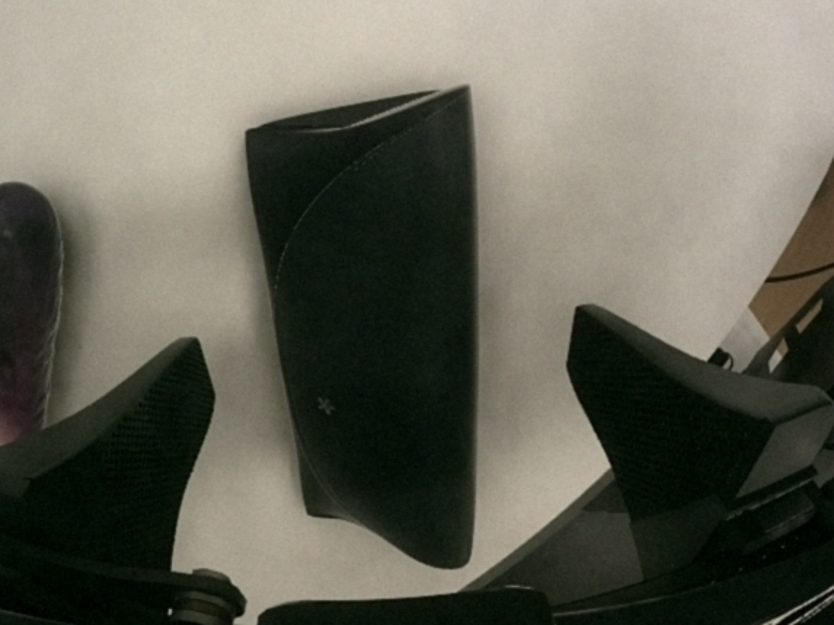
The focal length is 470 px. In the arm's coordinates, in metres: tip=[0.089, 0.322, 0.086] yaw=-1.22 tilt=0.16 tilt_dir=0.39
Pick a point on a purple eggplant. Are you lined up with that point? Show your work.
Purple eggplant: pixel (9, 392)
Spot straight below the gripper: (388, 345)
Offset right in the image ≈ -0.148 m
Offset up in the image ≈ -0.021 m
Image right, in the arm's axes = (cos(yaw), sin(yaw)) = (cos(-1.22), sin(-1.22)) = (0.344, -0.939)
Image up, in the arm's axes = (-sin(yaw), cos(yaw)) = (0.939, 0.344)
Move = offset right * image right + offset up * image up = -0.148 * (0.344, -0.939) + (-0.021) * (0.939, 0.344) = (-0.071, 0.132) m
Goal = tip + move = (0.089, 0.322) + (-0.071, 0.132) = (0.018, 0.454) m
Distance to move = sqrt((-0.071)^2 + 0.132^2) = 0.150 m
Lined up (within 0.02 m)? 0.150 >= 0.02, so no
